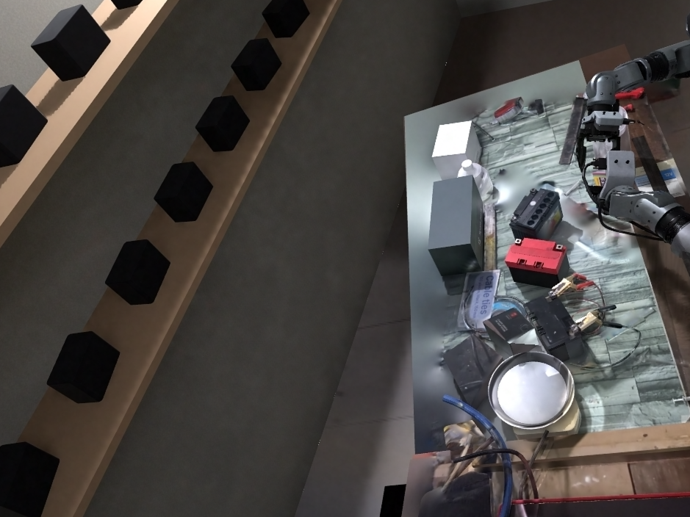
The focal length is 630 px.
Looking at this photo, what's the depth of the black box at x=478, y=365? -> Estimated at 1.3 metres.
quick q: the spot at pixel x=486, y=425 under 2 metres from the cam? (Y/N) -> Y.
Is the red battery at x=527, y=266 nearer the camera than the dark metal bar at x=575, y=128, or is it the reverse? -> The red battery, by the look of it.
Is the large grey box at x=450, y=213 farther from the camera than the round steel tray at x=545, y=388, or is it the other way around? -> the large grey box
